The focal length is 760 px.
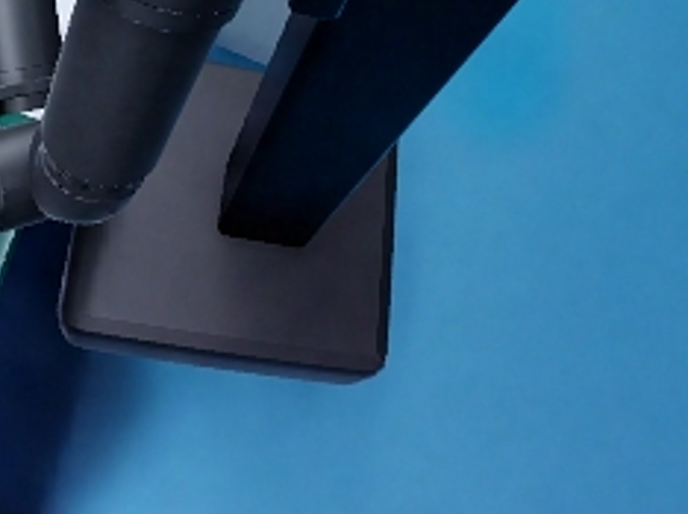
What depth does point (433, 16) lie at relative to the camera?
684mm

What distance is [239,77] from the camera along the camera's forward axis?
142.9cm

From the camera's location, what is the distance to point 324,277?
1.369m

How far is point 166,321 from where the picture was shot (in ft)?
4.137

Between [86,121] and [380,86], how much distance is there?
17.79 inches

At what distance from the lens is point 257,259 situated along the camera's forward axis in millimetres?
1340

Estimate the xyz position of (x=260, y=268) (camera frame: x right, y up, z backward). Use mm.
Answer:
(-148, -21, -1337)

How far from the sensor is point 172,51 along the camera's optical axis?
381mm

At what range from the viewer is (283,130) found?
3.056 feet

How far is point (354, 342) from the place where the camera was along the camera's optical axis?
1.352m

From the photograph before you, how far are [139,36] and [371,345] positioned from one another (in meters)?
1.040

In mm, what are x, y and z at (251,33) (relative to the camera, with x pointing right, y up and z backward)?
(-205, 498, -1638)

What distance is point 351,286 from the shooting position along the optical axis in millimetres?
1380

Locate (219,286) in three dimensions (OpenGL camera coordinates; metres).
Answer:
(-0.216, -0.052, -1.306)

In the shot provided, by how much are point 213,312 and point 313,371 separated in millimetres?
209
